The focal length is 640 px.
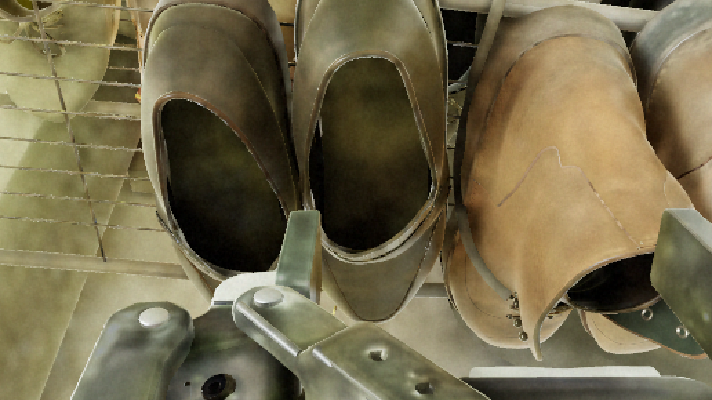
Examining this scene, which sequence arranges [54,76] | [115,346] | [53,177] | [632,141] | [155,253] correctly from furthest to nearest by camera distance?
[155,253]
[53,177]
[54,76]
[632,141]
[115,346]

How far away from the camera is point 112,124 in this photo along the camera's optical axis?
881 mm

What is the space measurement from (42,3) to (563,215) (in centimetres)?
48.1

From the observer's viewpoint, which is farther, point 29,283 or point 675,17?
point 29,283

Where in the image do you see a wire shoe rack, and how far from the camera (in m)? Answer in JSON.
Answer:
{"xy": [87, 264], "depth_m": 0.544}

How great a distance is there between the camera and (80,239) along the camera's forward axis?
0.77 metres

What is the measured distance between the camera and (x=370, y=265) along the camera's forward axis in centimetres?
45.2

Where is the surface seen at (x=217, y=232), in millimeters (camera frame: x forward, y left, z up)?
(465, 100, -24)

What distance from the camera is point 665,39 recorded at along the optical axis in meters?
0.35

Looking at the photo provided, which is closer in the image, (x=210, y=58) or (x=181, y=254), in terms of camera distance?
(x=210, y=58)

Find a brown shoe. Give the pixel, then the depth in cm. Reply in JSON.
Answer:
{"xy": [540, 88], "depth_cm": 33.1}

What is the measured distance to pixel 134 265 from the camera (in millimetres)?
546

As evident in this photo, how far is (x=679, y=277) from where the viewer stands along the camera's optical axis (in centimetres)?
14.7

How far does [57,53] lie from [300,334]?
539 mm

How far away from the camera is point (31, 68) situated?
57.7 cm

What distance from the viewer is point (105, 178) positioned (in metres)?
0.83

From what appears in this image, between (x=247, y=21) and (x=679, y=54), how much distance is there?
232 mm

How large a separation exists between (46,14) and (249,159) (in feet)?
0.70

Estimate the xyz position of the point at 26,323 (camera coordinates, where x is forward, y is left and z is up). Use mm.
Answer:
(665, 336, -126)
